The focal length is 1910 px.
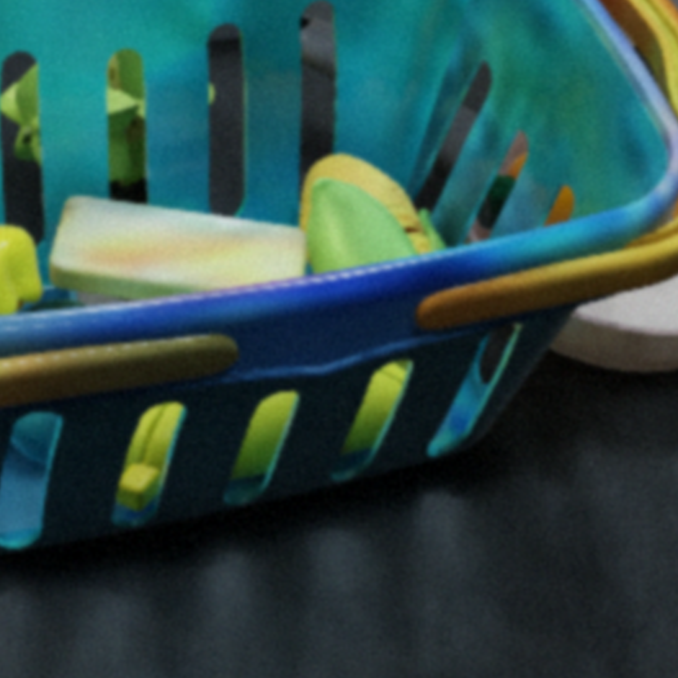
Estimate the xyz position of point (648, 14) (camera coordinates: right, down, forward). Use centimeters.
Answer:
(9.2, -9.6, 56.0)

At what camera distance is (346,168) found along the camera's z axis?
607 mm

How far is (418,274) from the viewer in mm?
462

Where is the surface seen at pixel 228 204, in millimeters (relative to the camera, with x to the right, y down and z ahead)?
(-38, -46, 662)

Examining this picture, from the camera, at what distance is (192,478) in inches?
20.90

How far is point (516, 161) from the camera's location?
648mm

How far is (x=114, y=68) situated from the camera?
0.641 m

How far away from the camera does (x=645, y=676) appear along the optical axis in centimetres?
54.2

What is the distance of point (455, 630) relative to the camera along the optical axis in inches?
21.49

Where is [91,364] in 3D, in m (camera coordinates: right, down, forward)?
(-0.056, 0.006, 0.436)

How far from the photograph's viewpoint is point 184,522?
56.2 centimetres

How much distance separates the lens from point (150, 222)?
1.959ft
